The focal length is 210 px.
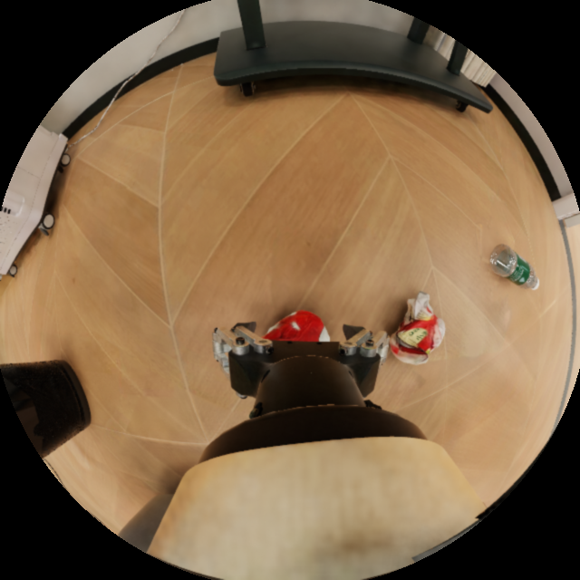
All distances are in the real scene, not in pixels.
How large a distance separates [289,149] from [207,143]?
149 mm

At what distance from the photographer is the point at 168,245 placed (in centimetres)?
27.2

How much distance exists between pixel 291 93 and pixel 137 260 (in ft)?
1.421

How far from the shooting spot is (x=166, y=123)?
292 millimetres

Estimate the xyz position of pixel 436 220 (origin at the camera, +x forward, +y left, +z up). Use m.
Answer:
(0.264, -0.237, 0.112)

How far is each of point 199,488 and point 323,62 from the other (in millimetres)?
473

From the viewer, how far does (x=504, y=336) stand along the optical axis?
0.247 m

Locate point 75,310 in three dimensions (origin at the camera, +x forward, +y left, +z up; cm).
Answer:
(27.2, 46.2, -4.4)

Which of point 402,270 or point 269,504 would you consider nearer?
point 269,504

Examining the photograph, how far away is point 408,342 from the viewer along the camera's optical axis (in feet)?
0.678

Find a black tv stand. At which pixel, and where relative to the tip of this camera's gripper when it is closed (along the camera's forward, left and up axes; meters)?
(232, 68), offset (-0.032, 0.112, 0.425)

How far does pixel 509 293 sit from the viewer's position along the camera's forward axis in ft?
0.824

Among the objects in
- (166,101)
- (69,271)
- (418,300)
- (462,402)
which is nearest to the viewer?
(418,300)

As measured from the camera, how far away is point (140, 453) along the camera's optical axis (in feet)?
0.823

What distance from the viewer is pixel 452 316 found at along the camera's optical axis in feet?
0.834

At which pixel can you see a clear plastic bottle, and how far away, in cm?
(523, 278), 20.6 cm

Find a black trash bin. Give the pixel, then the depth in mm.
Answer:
(76, 384), 248 mm

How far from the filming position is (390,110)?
28.0 centimetres

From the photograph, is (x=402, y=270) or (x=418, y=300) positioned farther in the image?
(x=402, y=270)

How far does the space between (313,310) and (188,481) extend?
0.242 m
